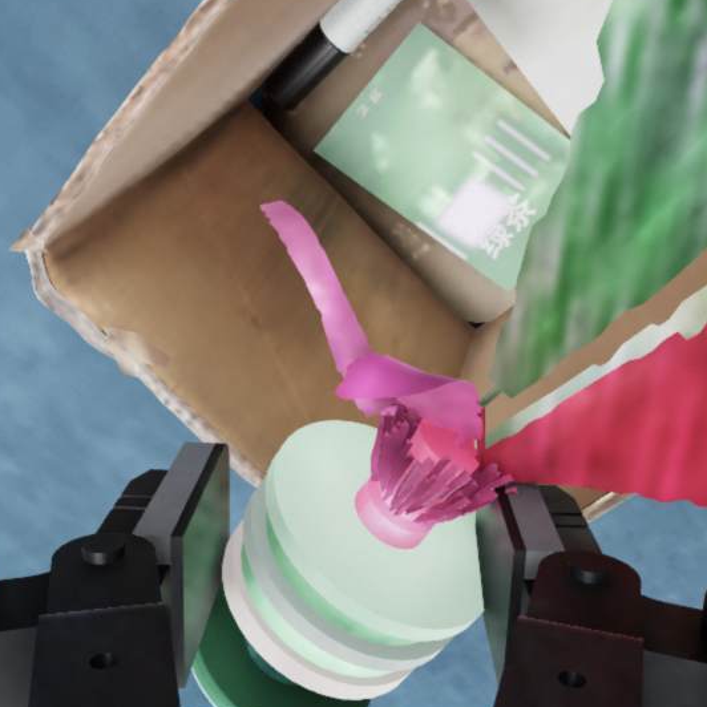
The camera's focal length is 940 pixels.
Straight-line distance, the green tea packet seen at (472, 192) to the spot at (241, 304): 11 cm.
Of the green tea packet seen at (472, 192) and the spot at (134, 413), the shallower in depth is the green tea packet seen at (472, 192).
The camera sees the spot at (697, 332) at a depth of 12 cm.
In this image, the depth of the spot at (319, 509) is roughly 14 cm.
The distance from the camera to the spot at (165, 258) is 26 cm.
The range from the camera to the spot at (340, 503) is 15 cm.
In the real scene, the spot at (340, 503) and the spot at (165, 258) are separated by 13 cm, point to point.
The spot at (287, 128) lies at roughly 35 cm from the camera.
